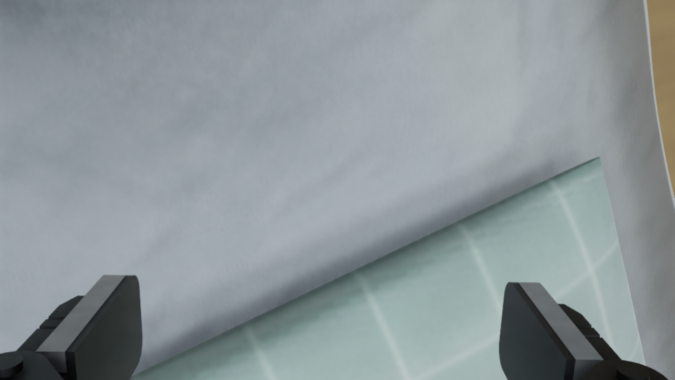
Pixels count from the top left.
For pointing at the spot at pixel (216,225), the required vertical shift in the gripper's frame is down.
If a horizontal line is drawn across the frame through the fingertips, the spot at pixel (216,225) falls above it.
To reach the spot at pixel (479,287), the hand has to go right.
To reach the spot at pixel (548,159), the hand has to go right.
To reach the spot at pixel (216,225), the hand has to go left.
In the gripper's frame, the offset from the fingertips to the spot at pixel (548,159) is 7.1 inches right, 1.5 inches down and 13.6 inches forward.
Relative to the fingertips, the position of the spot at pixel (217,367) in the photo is lower.
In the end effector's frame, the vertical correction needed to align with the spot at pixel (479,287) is 4.3 inches down.
